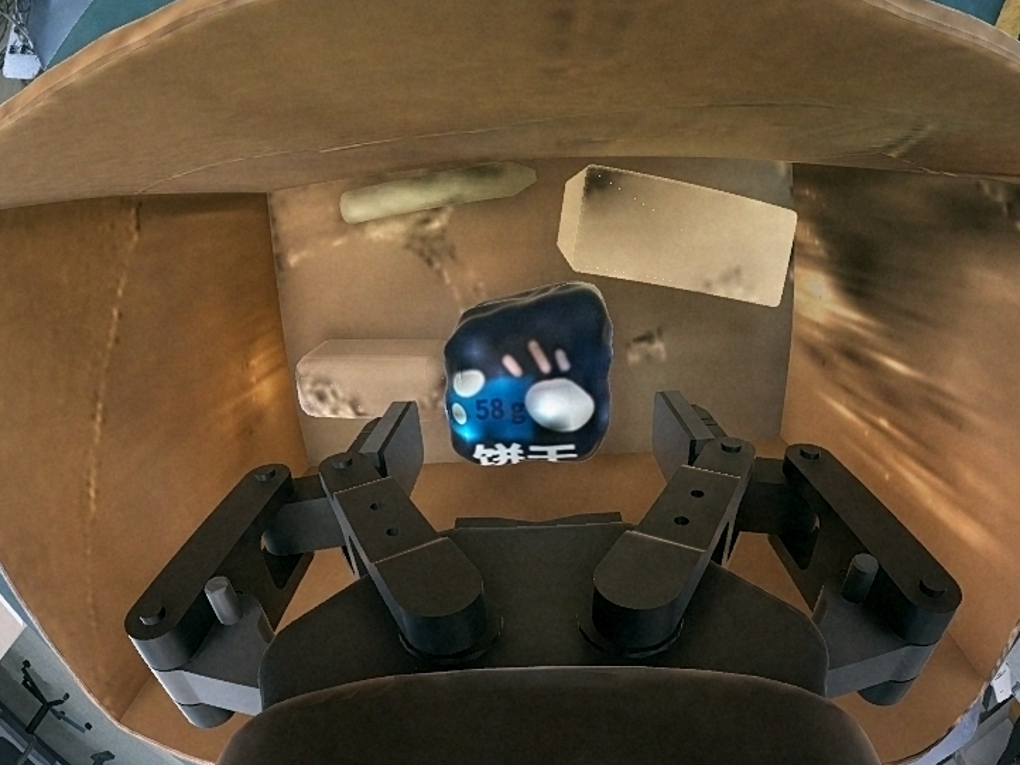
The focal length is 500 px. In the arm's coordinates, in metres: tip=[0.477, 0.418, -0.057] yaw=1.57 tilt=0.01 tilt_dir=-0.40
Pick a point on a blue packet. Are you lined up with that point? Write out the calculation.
Blue packet: at (554, 410)
Going straight down, the gripper lands at: (536, 415)
Gap right in the picture ≈ 0.006 m
Gap up in the picture ≈ 0.002 m
Picture right, in the arm's axes = (cos(yaw), sin(yaw)) = (cos(1.57), sin(1.57)) = (0.001, 1.000)
Picture up, in the arm's axes = (-sin(yaw), cos(yaw)) = (-1.000, 0.001)
Move = gap right × picture right + gap up × picture up = 0.006 × (0.001, 1.000) + 0.002 × (-1.000, 0.001) = (-0.002, 0.006) m
Target = tip + move = (0.477, 0.418) + (-0.002, 0.006) = (0.475, 0.424) m
Length of the move = √((-0.002)² + 0.006²) = 0.006 m
Lined up (within 0.02 m)? 0.006 < 0.02, so yes
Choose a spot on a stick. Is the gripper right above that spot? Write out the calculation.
Stick: at (358, 200)
Going straight down, the gripper lands at: (536, 415)
Gap right in the picture ≈ -0.061 m
Gap up in the picture ≈ 0.074 m
Picture right, in the arm's axes = (cos(yaw), sin(yaw)) = (cos(1.57), sin(1.57)) = (0.001, 1.000)
Picture up, in the arm's axes = (-sin(yaw), cos(yaw)) = (-1.000, 0.001)
Move = gap right × picture right + gap up × picture up = -0.061 × (0.001, 1.000) + 0.074 × (-1.000, 0.001) = (-0.074, -0.061) m
Target = tip + move = (0.477, 0.418) + (-0.074, -0.061) = (0.403, 0.357) m
Length of the move = √((-0.074)² + (-0.061)²) = 0.096 m
Lined up (within 0.02 m)? 0.096 ≥ 0.02, so no
